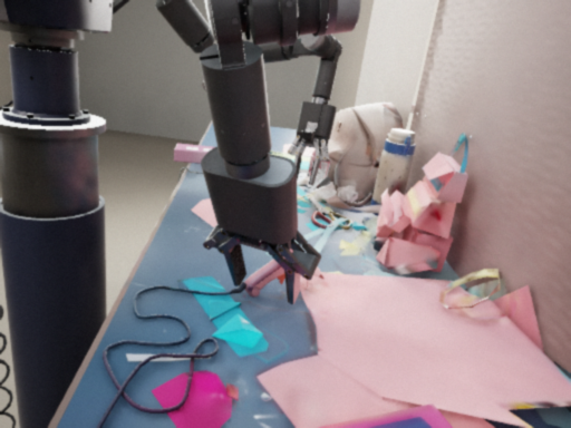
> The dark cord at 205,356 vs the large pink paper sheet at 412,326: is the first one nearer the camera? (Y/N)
Y
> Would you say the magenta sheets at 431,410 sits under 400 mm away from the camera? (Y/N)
N
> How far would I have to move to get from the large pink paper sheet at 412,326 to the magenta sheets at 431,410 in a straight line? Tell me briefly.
Best guess: 184 mm.
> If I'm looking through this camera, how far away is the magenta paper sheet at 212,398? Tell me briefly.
488 mm or so.
